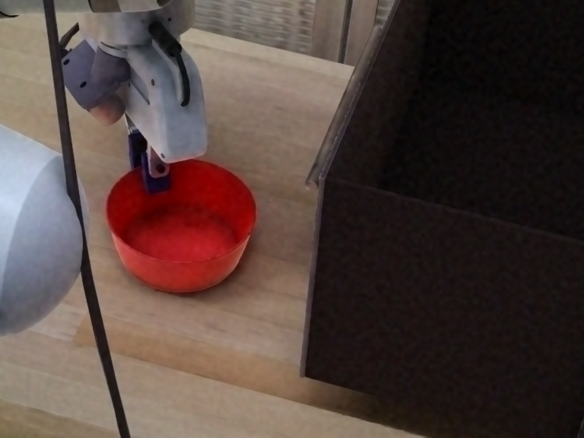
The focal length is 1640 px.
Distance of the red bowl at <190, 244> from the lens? 1.32 m
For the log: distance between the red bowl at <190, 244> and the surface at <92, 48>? 0.17 m
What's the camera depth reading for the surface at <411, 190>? 1.32 m
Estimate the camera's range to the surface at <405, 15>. 1.21 m
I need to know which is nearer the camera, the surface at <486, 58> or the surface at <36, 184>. The surface at <36, 184>
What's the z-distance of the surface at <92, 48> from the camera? 1.30 m
